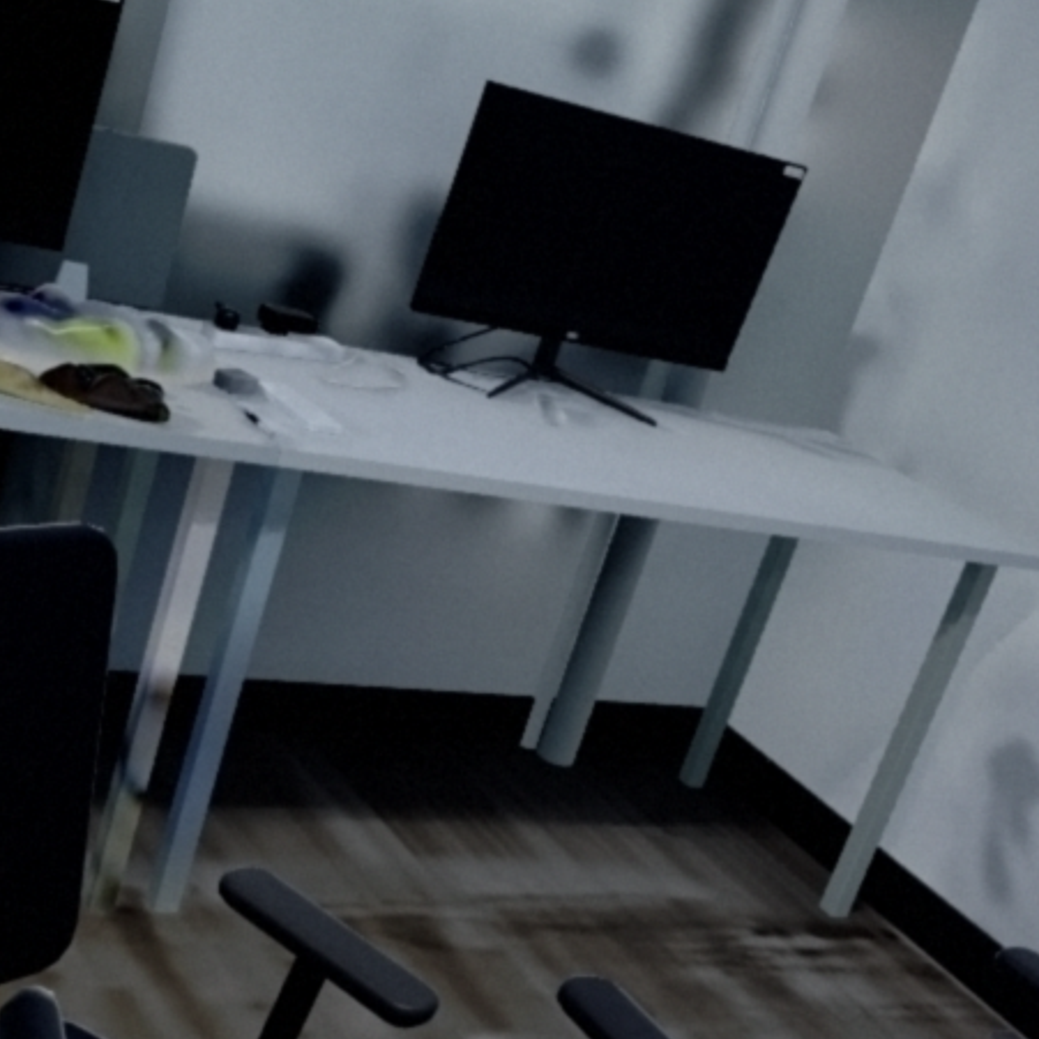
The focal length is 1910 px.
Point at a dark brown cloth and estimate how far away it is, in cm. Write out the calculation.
Location: (137, 399)
Edges: (46, 370), (165, 404)
Span in the image = sqrt((165 - 46)^2 + (404 - 370)^2) = 124 px
True span: about 15.6 cm
Distance from the camera = focal length * true span / span in the image = 1910 * 15.6 / 124 = 240.3 cm
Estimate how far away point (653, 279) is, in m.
3.188
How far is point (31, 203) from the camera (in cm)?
264.0
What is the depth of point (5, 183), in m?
2.610
